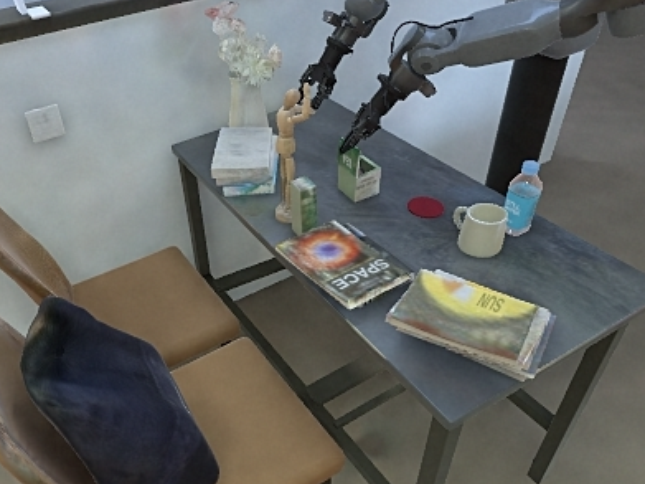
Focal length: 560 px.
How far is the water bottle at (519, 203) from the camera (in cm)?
126.5
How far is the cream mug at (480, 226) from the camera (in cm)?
123.4
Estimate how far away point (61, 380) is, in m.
0.922
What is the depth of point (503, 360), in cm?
86.9
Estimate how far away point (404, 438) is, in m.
1.733
